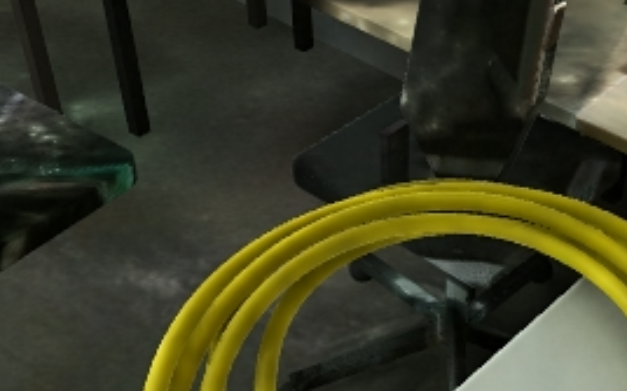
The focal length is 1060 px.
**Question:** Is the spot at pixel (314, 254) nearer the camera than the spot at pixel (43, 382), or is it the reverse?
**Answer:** the spot at pixel (314, 254)

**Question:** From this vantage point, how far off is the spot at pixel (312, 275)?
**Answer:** 285 millimetres

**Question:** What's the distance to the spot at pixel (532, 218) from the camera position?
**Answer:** 285 millimetres

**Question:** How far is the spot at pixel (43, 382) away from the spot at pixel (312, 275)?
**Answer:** 1955 millimetres

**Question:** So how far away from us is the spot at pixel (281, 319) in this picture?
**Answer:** 272 millimetres

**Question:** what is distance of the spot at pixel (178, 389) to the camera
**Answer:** 248 millimetres

